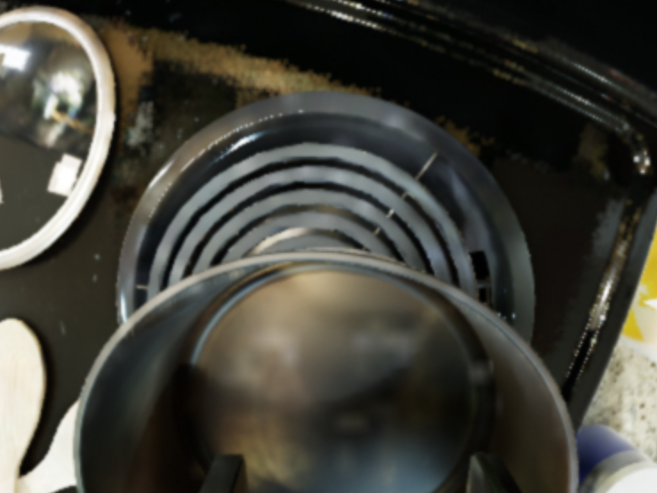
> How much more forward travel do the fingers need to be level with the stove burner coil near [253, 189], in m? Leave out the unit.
0.149
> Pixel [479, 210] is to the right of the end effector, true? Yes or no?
Yes.
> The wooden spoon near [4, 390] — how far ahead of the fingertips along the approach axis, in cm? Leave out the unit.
14.3
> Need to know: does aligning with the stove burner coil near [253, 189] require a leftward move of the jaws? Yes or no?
Yes.
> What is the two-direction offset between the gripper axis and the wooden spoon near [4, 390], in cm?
left: 22.7 / down: 5.4
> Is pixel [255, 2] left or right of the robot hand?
left
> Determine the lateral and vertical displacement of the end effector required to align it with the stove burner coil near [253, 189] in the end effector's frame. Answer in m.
left: 0.050 / up: 0.068
